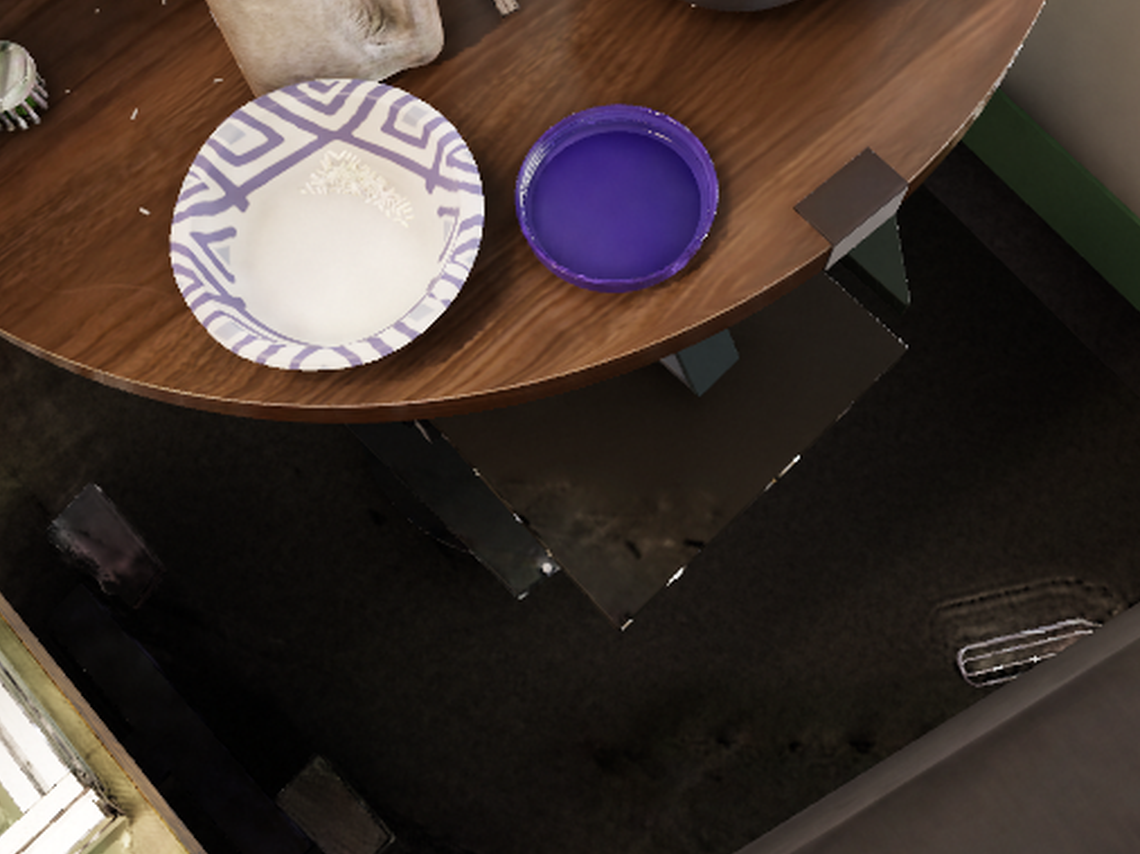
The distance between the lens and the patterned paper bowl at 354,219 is 0.565 m.
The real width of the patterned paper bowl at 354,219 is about 0.146 m.
